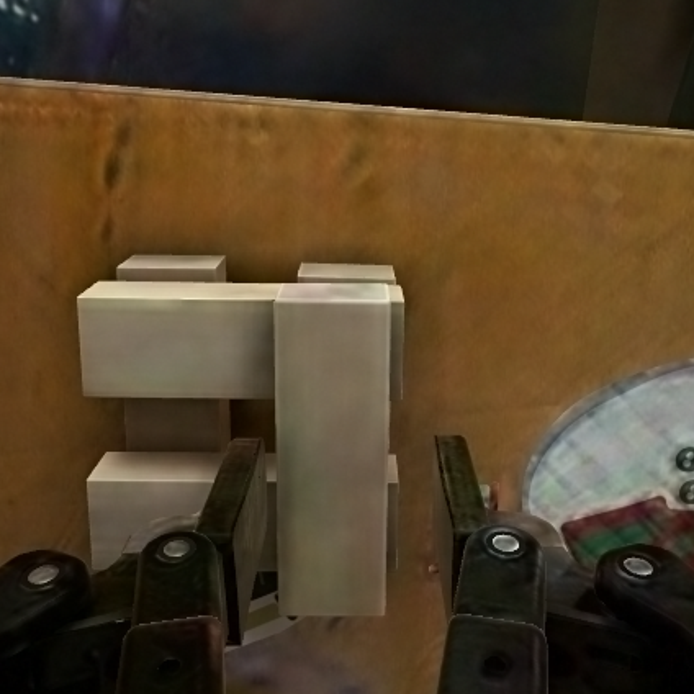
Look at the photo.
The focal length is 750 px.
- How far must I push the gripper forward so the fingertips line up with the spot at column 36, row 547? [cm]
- 4.5 centimetres
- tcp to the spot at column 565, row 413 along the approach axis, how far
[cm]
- 4.7 centimetres
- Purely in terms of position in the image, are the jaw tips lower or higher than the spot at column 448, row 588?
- higher
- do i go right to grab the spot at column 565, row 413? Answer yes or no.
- yes
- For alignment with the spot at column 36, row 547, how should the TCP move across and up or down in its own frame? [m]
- left 0.091 metres; down 0.048 metres
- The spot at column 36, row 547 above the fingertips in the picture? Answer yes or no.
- no
